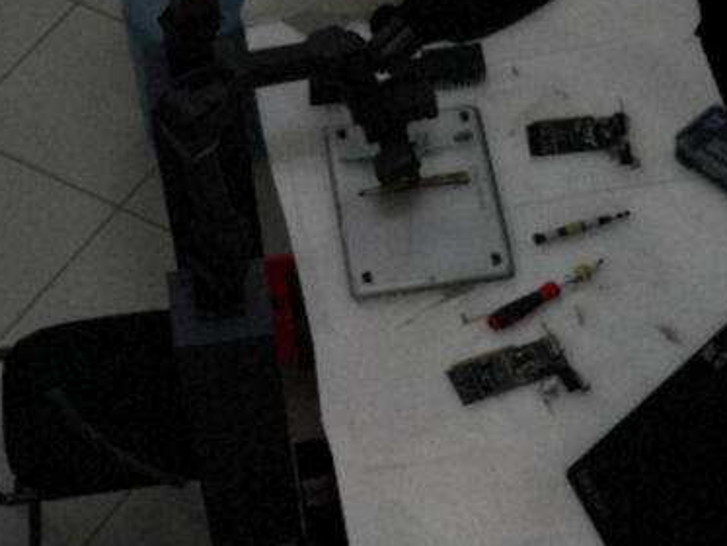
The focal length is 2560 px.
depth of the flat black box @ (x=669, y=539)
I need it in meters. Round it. Approximately 3.2 metres
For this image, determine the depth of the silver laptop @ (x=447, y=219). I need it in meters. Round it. Approximately 3.6 metres
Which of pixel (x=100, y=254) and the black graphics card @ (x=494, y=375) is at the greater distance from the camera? Pixel (x=100, y=254)
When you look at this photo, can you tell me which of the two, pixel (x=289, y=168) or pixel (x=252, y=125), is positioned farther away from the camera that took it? Pixel (x=252, y=125)
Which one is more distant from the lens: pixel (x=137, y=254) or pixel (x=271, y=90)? Pixel (x=137, y=254)
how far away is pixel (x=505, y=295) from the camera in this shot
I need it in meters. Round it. Approximately 3.5 metres
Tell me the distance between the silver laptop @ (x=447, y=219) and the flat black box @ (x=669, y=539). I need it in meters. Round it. Approximately 0.6 metres
